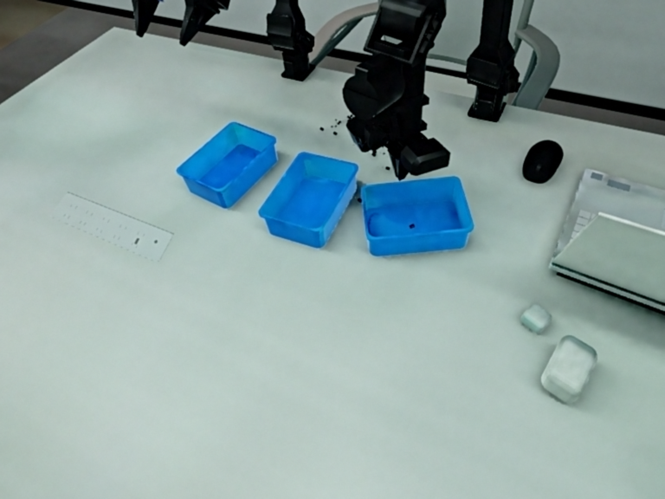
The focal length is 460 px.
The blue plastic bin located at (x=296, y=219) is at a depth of 84.2 centimetres.
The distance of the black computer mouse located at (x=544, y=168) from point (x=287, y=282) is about 49.8 centimetres.
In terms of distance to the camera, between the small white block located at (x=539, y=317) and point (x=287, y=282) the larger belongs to point (x=287, y=282).
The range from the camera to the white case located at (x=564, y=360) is 58.3 centimetres.
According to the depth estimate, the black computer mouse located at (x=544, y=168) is 82.8 centimetres from the camera.
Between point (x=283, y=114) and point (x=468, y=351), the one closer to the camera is point (x=468, y=351).
